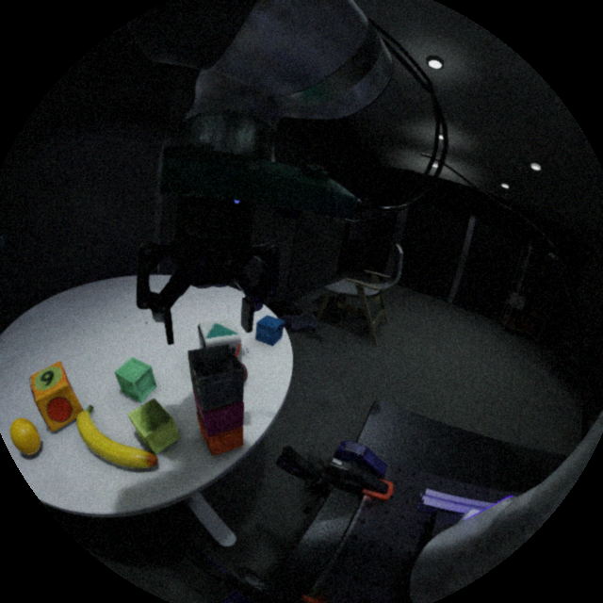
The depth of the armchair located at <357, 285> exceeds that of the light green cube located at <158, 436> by 186.5 cm.
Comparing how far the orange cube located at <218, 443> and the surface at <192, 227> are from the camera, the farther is the orange cube located at <218, 443>.
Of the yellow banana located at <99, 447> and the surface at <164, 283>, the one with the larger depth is the surface at <164, 283>.
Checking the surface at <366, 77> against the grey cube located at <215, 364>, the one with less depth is the surface at <366, 77>.
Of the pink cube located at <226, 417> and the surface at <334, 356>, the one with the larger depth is the surface at <334, 356>.
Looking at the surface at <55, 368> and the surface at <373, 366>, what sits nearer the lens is the surface at <55, 368>.
